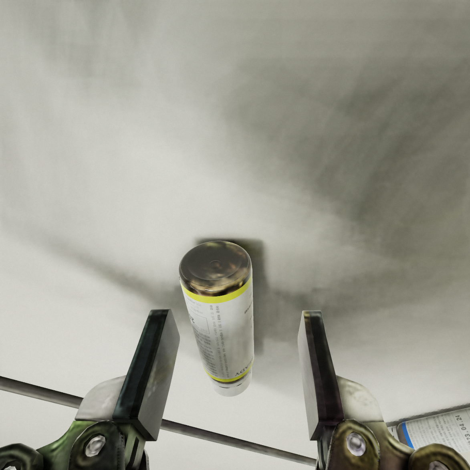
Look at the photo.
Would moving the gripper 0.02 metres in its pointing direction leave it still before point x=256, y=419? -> No
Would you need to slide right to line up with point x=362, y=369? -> Yes
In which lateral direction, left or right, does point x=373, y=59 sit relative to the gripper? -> right
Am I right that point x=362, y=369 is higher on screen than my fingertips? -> No.
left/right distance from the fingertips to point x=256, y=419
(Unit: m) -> 0.008 metres right, approximately.
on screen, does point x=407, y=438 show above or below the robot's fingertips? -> In the picture, point x=407, y=438 is below the robot's fingertips.
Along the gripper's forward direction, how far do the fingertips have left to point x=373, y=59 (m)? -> Still 0.011 metres.
